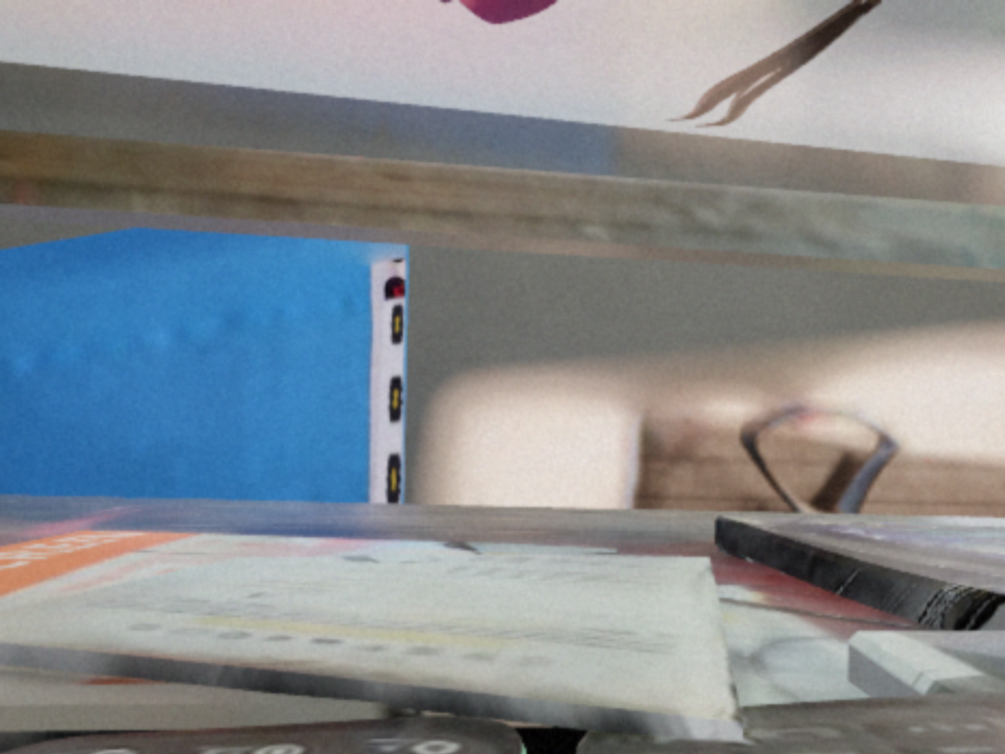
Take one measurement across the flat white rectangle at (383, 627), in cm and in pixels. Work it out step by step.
Real size: about 9.6 cm
Edge pixels: (26, 605), (727, 649)
Size in the image = sqrt((727 - 26)^2 + (649 - 605)^2) = 702 px
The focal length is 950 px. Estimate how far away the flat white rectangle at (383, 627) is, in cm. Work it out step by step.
Depth = focal length * real size / size in the image = 950 * 9.6 / 702 = 13.0 cm
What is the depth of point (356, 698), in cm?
10.2
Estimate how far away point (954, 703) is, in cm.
10.8
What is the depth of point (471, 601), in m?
0.145
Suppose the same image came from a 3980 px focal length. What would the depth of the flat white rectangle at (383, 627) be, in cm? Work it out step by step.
Depth = focal length * real size / size in the image = 3980 * 9.6 / 702 = 54.4 cm
